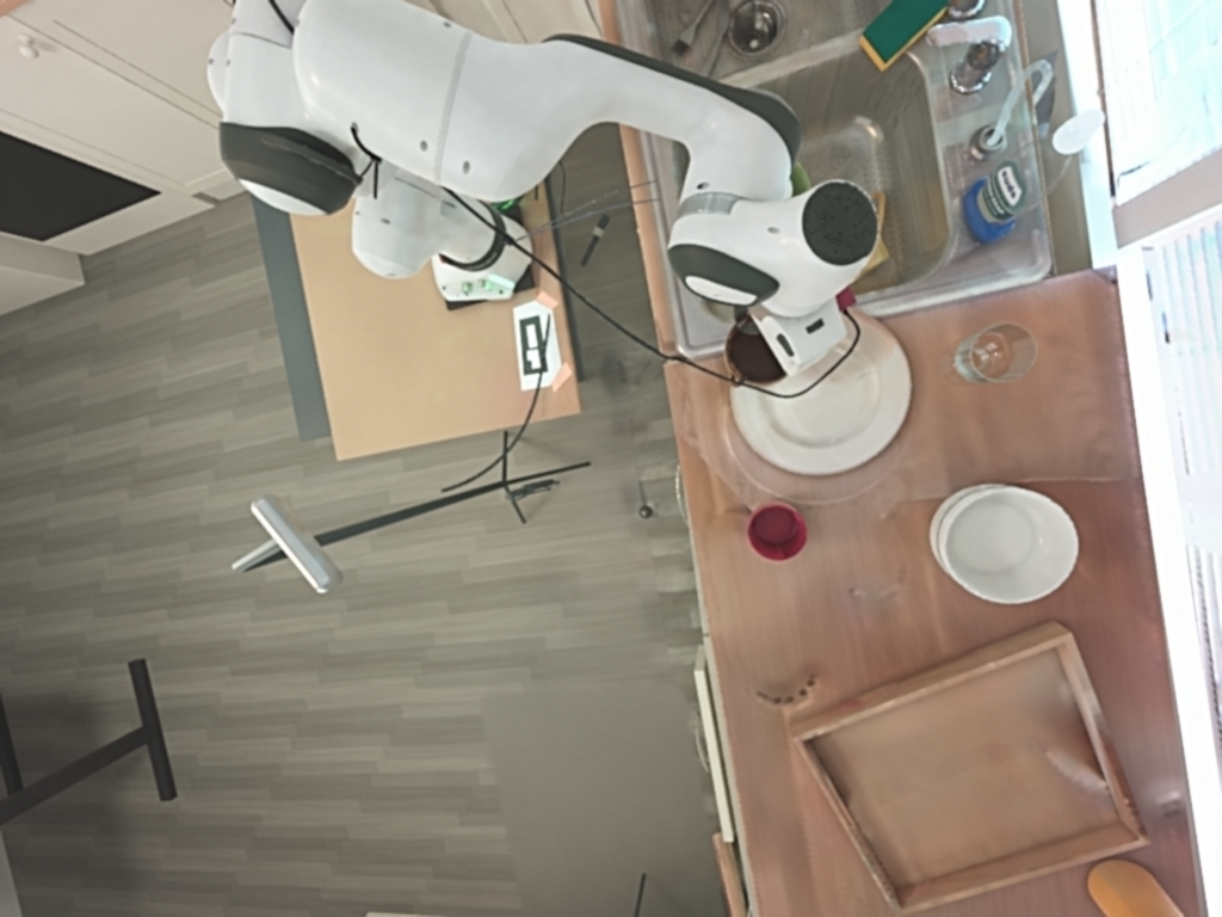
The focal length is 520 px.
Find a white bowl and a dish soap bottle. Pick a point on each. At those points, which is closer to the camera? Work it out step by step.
White bowl: at (985, 545), depth ≈ 76.8 cm
Dish soap bottle: at (1004, 197), depth ≈ 66.9 cm
Depths: 66.9 < 76.8
Closer: dish soap bottle
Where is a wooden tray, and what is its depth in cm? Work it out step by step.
Position in the image: (964, 767)
Edges: (845, 829), (1108, 729)
Span in the image = √((1108 − 845)² + (829 − 729)²) = 281 px
Real span ≈ 41.2 cm
Distance from the camera = focal length × real span / span in the image = 520 × 41.2 / 281 = 76.2 cm
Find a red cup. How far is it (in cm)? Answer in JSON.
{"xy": [782, 543], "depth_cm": 86.7}
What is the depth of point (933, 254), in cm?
82.6
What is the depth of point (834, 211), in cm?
42.6
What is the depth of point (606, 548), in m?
1.906
